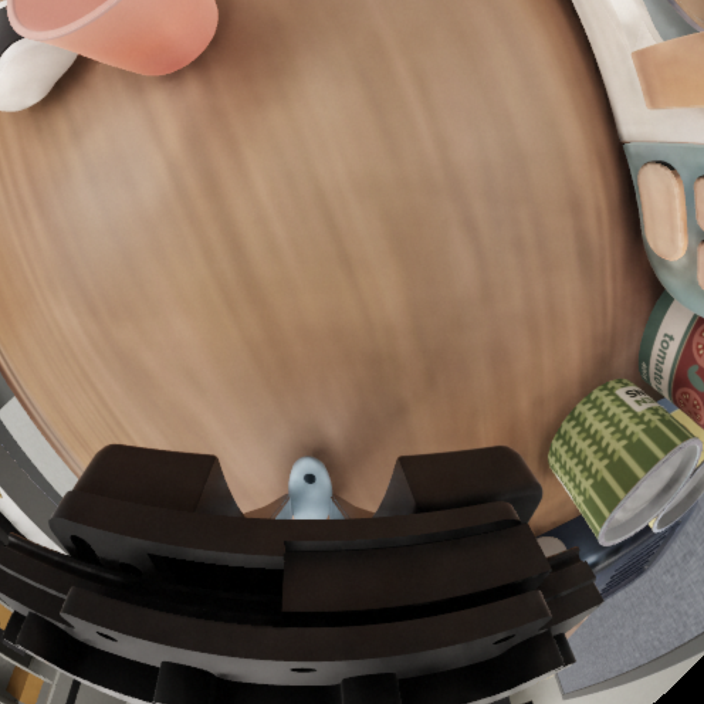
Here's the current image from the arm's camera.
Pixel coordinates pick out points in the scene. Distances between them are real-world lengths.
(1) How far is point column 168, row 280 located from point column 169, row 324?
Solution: 1.6 centimetres.
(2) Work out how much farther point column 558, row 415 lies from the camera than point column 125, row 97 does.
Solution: 7.2 centimetres.
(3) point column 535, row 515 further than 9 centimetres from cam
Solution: Yes.
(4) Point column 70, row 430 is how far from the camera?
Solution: 12.7 centimetres.
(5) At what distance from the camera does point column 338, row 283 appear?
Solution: 10.6 centimetres.
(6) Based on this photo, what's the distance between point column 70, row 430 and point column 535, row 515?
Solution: 26.2 centimetres.
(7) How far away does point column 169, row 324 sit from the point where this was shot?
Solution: 10.8 centimetres.
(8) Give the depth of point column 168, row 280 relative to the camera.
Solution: 10.1 centimetres.
